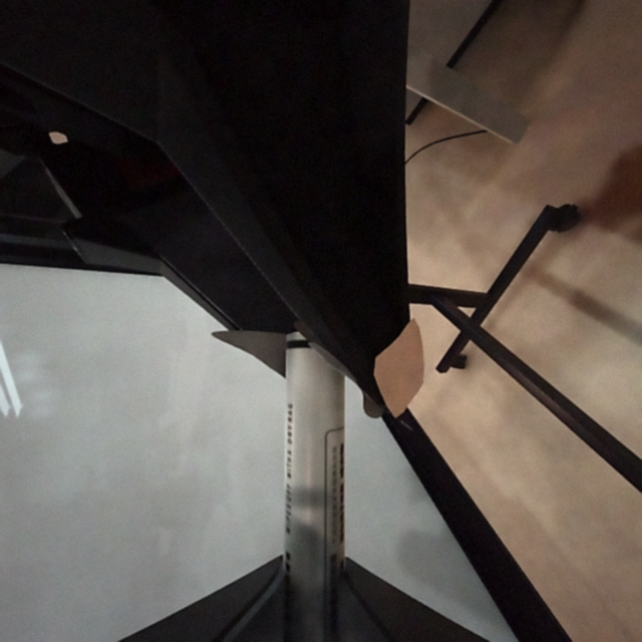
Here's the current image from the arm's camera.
<question>the depth at pixel (379, 290)?
[a] 6.1 centimetres
[b] 9.6 centimetres</question>
<answer>a</answer>
<question>How far away does pixel (627, 516) sit from the point where this was shot?
[a] 43.9 centimetres
[b] 64.2 centimetres</question>
<answer>b</answer>
<question>Which is further into the scene, pixel (85, 226) or pixel (602, 7)?
[a] pixel (602, 7)
[b] pixel (85, 226)</question>
<answer>a</answer>
<question>Is pixel (312, 465) less than 10 centimetres out from the lens?
[a] No
[b] Yes</question>
<answer>b</answer>
<question>Next, the distance between pixel (627, 516) and pixel (612, 299).
[a] 46.6 centimetres
[b] 18.5 centimetres
[c] 29.4 centimetres
[d] 73.9 centimetres</question>
<answer>a</answer>
<question>100 centimetres: is pixel (612, 299) farther than that from the camera?
[a] No
[b] Yes</question>
<answer>a</answer>
